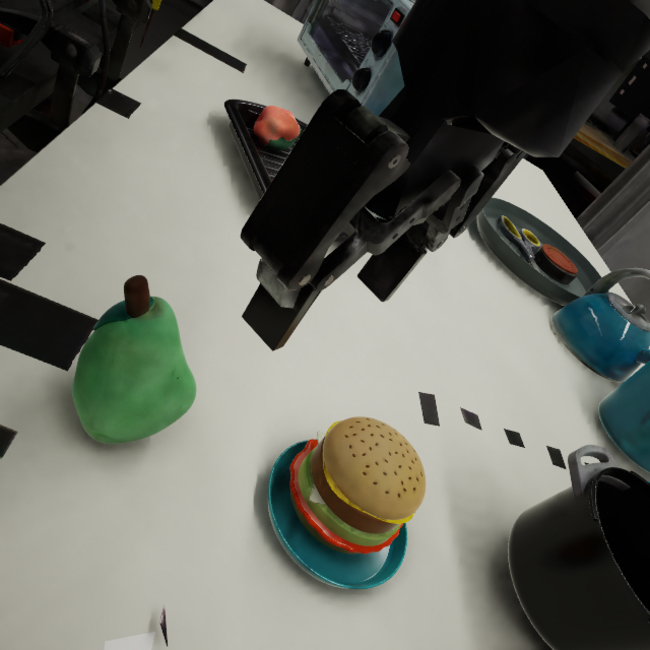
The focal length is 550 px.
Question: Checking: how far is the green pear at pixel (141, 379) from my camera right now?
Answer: 28.5 centimeters

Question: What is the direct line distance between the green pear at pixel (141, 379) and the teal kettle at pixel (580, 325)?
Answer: 60.6 centimeters

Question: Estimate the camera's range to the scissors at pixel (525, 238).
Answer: 93.3 centimeters

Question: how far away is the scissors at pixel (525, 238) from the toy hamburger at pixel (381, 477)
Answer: 73.4 centimeters

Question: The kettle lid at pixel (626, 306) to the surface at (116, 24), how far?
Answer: 74.6 centimeters

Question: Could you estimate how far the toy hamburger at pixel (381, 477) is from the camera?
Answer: 30.8 centimeters

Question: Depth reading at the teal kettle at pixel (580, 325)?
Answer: 71.7 centimeters

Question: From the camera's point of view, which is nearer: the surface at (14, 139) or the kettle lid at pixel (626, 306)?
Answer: the kettle lid at pixel (626, 306)

